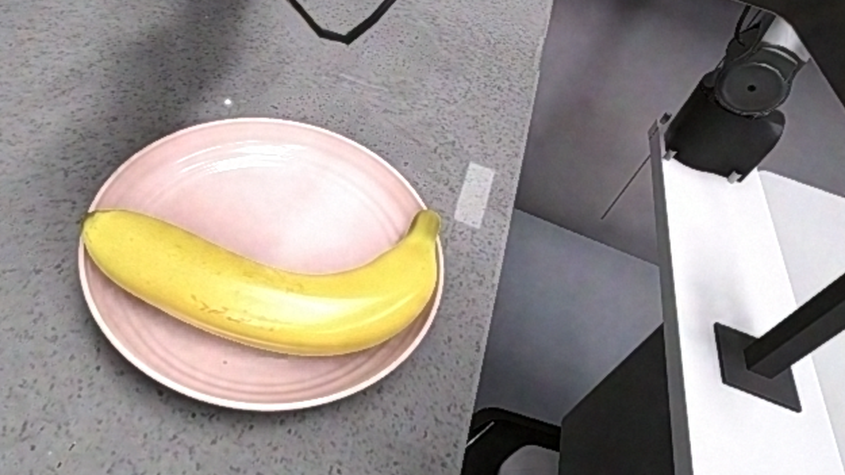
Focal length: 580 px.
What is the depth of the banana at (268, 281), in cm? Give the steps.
Physical span: about 15.2 cm
Edge pixels: (115, 281), (435, 283)
Span in pixels = sqrt((435 - 115)^2 + (283 - 281)^2) = 320 px
Distance = focal length * physical span / span in pixels = 580 * 15.2 / 320 = 27.6 cm
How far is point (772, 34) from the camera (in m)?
0.54
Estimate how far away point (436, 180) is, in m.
0.41
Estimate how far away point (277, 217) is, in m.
0.35
